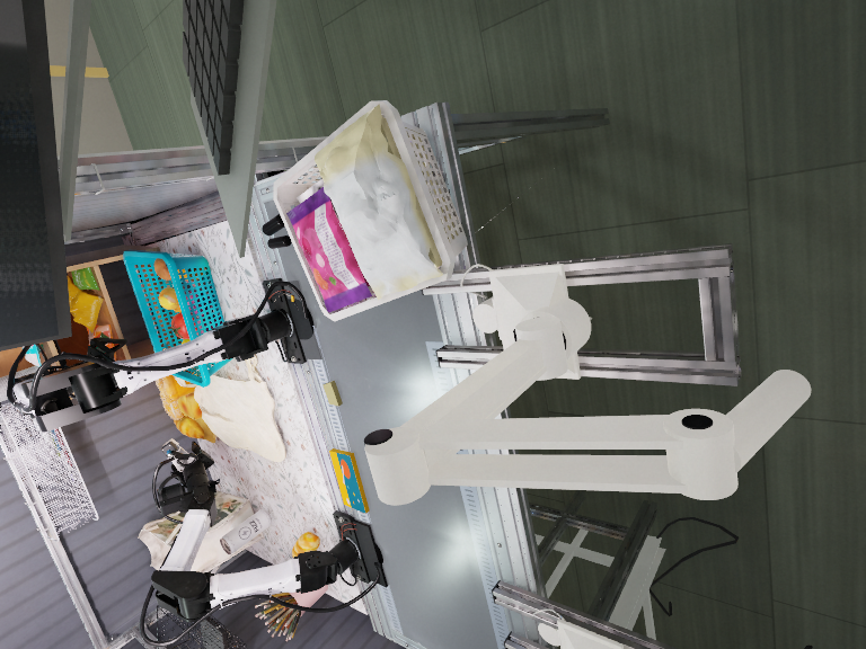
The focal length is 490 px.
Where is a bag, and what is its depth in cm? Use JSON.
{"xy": [383, 192], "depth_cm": 62.0}
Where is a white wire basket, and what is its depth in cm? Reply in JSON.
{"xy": [32, 458], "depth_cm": 129.5}
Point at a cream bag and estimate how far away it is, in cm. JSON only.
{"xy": [246, 426], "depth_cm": 136.0}
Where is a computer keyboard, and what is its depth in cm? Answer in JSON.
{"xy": [214, 46], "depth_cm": 41.7}
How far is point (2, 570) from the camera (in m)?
1.345
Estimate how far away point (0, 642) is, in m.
1.342
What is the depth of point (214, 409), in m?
1.428
